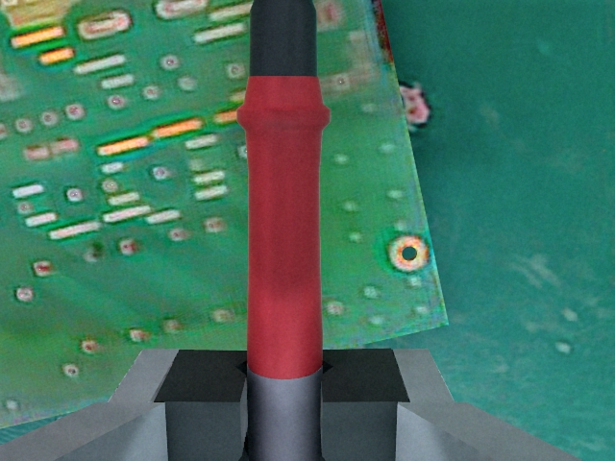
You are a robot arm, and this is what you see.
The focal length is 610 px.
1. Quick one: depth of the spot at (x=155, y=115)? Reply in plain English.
Roughly 12.0 cm from the viewpoint.
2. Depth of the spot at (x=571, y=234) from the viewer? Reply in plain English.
The depth is 16.5 cm.
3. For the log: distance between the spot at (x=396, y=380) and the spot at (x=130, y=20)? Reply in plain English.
Roughly 8.6 cm.
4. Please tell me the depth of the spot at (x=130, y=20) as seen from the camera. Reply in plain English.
The camera is 11.6 cm from the spot at (x=130, y=20).
